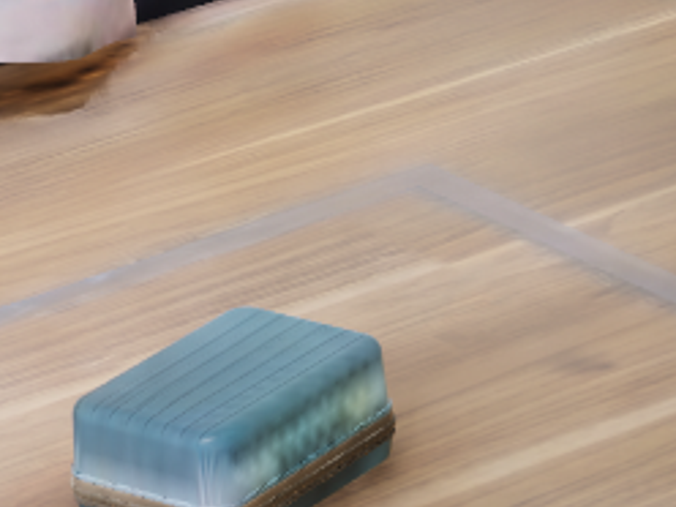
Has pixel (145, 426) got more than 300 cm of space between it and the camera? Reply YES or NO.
NO
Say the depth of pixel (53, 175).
201 cm
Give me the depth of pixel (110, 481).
166 cm
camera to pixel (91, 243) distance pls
193 cm
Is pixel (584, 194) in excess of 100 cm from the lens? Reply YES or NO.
YES
